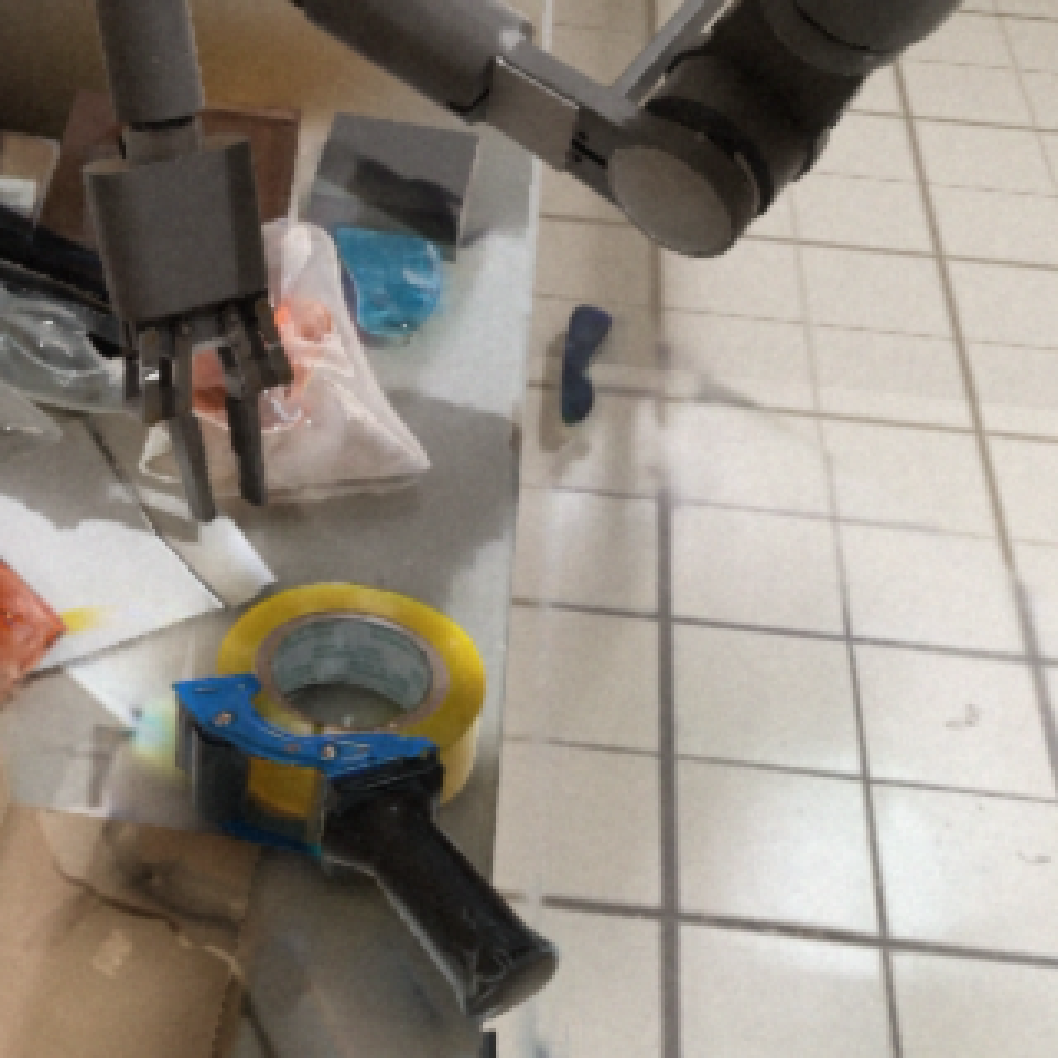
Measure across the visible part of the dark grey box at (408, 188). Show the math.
Physical size ≈ 11.1 cm
Endpoints: (314, 172), (469, 199)
Apparent size = sqrt((469 - 314)^2 + (199 - 172)^2) = 157 px
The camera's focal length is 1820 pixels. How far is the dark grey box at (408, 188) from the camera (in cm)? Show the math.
Distance = focal length * physical size / apparent size = 1820 * 11.1 / 157 = 128.7 cm
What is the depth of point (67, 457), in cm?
109.0
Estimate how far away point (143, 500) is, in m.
1.06
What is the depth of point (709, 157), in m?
0.83
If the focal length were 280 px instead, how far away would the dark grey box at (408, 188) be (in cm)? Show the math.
Distance = focal length * physical size / apparent size = 280 * 11.1 / 157 = 19.8 cm
